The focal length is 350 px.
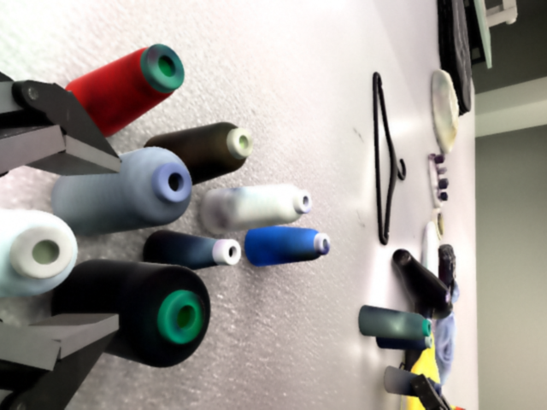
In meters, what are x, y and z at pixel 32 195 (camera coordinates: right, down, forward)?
(-0.170, -0.007, 0.234)

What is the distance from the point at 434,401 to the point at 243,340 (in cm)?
37.8

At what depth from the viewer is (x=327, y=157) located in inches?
23.53

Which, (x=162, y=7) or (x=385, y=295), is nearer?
(x=162, y=7)

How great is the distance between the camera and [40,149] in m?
0.100

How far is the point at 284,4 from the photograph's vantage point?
529 mm

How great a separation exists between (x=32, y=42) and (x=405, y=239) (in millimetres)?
856

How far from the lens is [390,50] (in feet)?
3.087

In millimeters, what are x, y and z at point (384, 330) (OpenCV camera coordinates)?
(190, 218, 607)

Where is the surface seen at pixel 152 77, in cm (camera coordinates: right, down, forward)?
(-7.4, -7.8, 20.6)

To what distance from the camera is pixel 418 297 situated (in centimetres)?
83.3

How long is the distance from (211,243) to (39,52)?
19.0 cm

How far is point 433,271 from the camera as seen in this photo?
1023 mm

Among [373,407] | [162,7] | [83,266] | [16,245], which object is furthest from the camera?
[373,407]

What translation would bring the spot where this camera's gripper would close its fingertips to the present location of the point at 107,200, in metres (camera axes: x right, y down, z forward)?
(-0.019, -0.020, 0.049)

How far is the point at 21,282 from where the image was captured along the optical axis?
149 millimetres

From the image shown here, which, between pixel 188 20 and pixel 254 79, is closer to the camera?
pixel 188 20

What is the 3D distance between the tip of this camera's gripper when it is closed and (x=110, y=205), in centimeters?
5.4

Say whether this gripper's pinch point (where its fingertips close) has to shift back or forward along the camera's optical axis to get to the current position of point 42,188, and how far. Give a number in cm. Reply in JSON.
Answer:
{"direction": "forward", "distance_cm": 8.9}

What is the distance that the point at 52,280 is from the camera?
0.522 feet

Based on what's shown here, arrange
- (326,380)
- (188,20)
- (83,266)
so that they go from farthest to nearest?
(326,380), (188,20), (83,266)

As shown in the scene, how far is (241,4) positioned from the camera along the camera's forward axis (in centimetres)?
44.4

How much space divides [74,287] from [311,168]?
0.395 metres

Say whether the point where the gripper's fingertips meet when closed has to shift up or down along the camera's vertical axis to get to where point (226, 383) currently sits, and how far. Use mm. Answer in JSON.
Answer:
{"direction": "down", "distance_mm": 173}

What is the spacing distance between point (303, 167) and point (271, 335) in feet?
0.808

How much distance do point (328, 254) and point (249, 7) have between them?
0.382 metres

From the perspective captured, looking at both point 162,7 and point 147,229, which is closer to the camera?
point 147,229
